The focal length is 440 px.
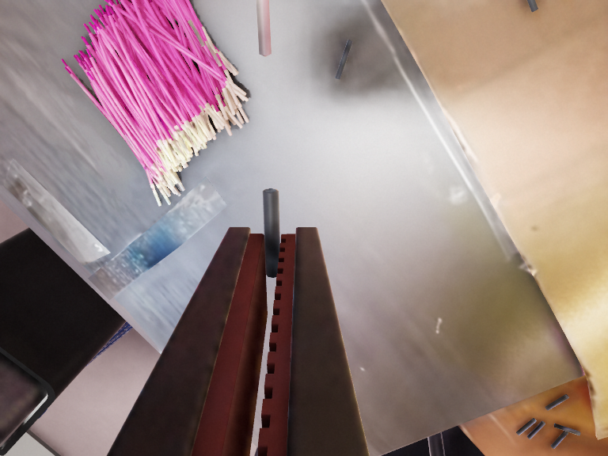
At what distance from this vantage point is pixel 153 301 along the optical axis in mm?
357

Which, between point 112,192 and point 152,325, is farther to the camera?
point 152,325

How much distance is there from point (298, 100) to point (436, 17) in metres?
0.09

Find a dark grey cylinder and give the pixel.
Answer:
(274, 209)

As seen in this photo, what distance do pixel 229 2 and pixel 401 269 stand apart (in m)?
0.20

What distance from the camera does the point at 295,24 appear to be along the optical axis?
25.1 centimetres

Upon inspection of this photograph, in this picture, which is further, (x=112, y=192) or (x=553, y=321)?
(x=112, y=192)

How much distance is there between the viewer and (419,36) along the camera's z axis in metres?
0.24

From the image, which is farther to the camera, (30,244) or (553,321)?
(30,244)

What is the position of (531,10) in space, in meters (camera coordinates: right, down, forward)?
(0.114, -0.109, 0.220)

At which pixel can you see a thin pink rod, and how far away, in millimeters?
(135, 70), 254 millimeters

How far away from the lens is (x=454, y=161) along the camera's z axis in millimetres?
266

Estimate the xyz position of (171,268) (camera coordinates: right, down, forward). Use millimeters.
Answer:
(-102, 32, 339)

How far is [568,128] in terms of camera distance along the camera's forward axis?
0.24 meters

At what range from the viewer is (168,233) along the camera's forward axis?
326mm

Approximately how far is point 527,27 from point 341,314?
0.703 ft

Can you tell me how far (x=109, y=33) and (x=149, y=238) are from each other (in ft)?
0.47

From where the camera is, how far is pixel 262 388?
0.37 metres

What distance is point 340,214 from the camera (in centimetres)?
29.4
